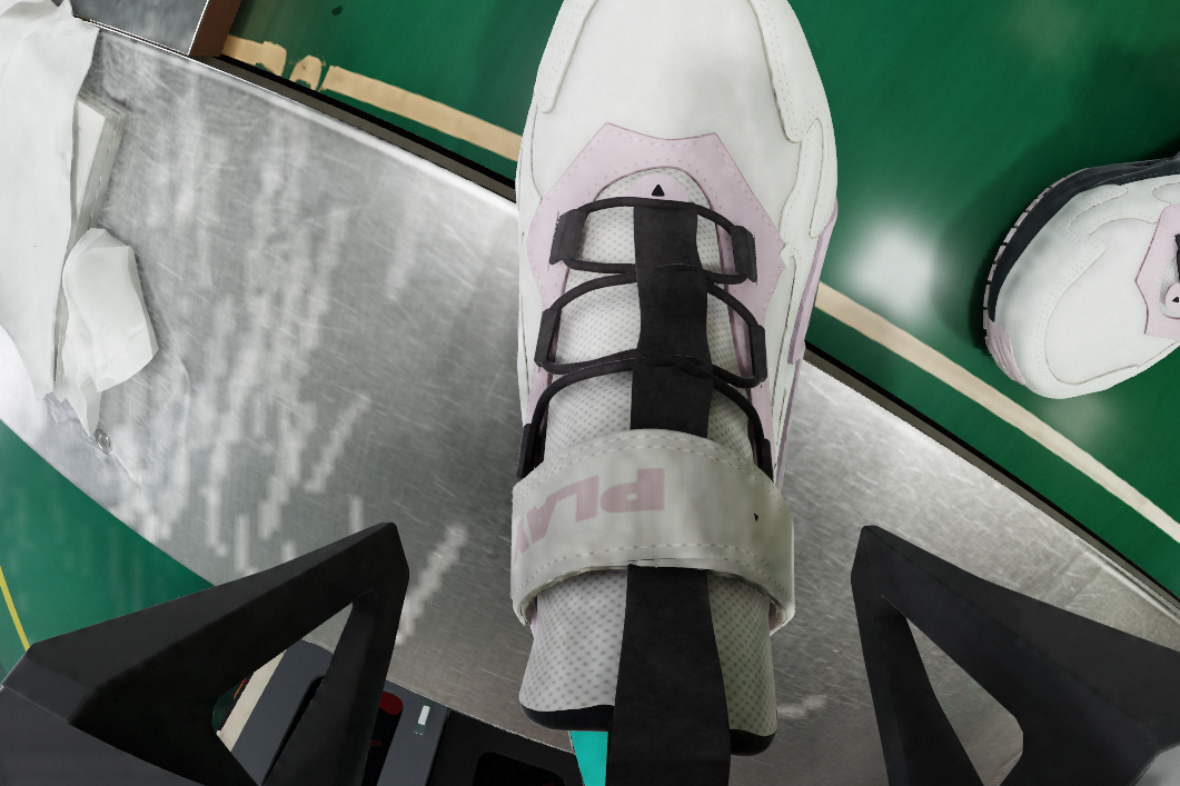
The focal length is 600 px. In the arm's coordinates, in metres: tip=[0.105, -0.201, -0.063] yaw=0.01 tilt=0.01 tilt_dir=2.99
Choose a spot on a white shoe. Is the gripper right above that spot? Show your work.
White shoe: pixel (1113, 275)
Going straight down, the gripper lands at: (629, 509)
Error right in the picture ≈ 0.181 m
Error up in the picture ≈ 0.042 m
Picture right, in the arm's axes = (cos(yaw), sin(yaw)) = (cos(0.01), sin(0.01)) = (1.000, 0.010)
Picture up, in the arm's axes = (-sin(yaw), cos(yaw)) = (-0.010, 1.000)
Move = error right × picture right + error up × picture up = 0.181 × (1.000, 0.010) + 0.042 × (-0.010, 1.000) = (0.181, 0.044) m
Target = tip + move = (0.105, -0.201) + (0.181, 0.044) = (0.286, -0.157) m
Length of the move = √(0.181² + 0.044²) = 0.186 m
Lined up (within 0.02 m)? 0.186 ≥ 0.02, so no
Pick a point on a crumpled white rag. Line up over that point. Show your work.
Crumpled white rag: pixel (112, 342)
Going straight down, the gripper lands at: (629, 509)
Error right in the picture ≈ -0.267 m
Error up in the picture ≈ 0.014 m
Picture right, in the arm's axes = (cos(yaw), sin(yaw)) = (cos(0.01), sin(0.01)) = (1.000, 0.010)
Picture up, in the arm's axes = (-sin(yaw), cos(yaw)) = (-0.010, 1.000)
Move = error right × picture right + error up × picture up = -0.267 × (1.000, 0.010) + 0.014 × (-0.010, 1.000) = (-0.267, 0.011) m
Target = tip + move = (0.105, -0.201) + (-0.267, 0.011) = (-0.162, -0.190) m
Length of the move = √((-0.267)² + 0.011²) = 0.267 m
Lined up to begin with (within 0.02 m)? 0.267 ≥ 0.02, so no
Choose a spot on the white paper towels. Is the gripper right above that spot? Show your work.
White paper towels: pixel (6, 241)
Going straight down, the gripper lands at: (629, 509)
Error right in the picture ≈ -0.353 m
Error up in the picture ≈ 0.082 m
Picture right, in the arm's axes = (cos(yaw), sin(yaw)) = (cos(0.01), sin(0.01)) = (1.000, 0.010)
Picture up, in the arm's axes = (-sin(yaw), cos(yaw)) = (-0.010, 1.000)
Move = error right × picture right + error up × picture up = -0.353 × (1.000, 0.010) + 0.082 × (-0.010, 1.000) = (-0.354, 0.078) m
Target = tip + move = (0.105, -0.201) + (-0.354, 0.078) = (-0.249, -0.123) m
Length of the move = √((-0.354)² + 0.078²) = 0.362 m
Lined up (within 0.02 m)? 0.362 ≥ 0.02, so no
